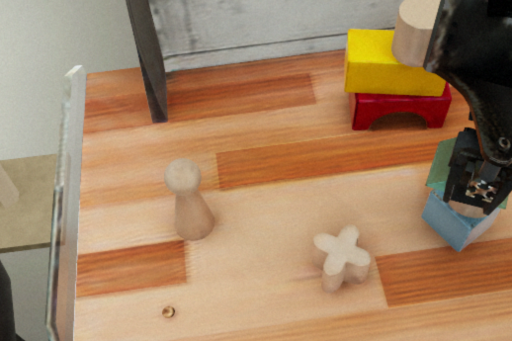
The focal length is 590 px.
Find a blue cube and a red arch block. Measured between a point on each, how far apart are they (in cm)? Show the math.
Blue cube: at (456, 229), depth: about 32.9 cm
Red arch block: at (429, 107), depth: about 37.4 cm
Difference across the image: about 7.4 cm
Depth difference = 37.4 - 32.9 = 4.5 cm
Straight-line distance = sqrt(difference across the image^2 + depth difference^2) = sqrt(7.4^2 + 4.5^2) = 8.7 cm
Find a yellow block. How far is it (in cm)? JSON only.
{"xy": [364, 68], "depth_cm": 35.3}
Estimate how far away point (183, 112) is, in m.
0.408
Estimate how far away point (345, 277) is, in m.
0.329
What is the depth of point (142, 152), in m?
0.389
